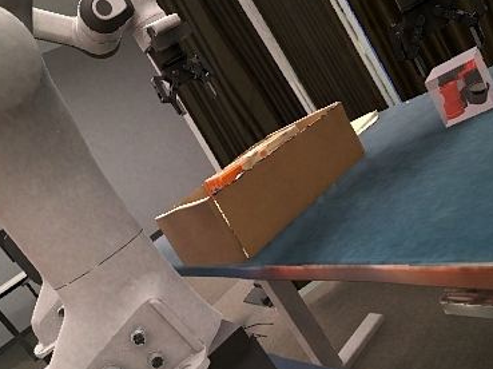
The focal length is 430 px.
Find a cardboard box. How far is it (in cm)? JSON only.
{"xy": [297, 165], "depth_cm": 77.3}
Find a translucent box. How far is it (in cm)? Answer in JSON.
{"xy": [474, 90], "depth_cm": 68.7}
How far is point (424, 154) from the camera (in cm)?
68.1
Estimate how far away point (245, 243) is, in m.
0.700
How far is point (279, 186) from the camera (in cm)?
75.0
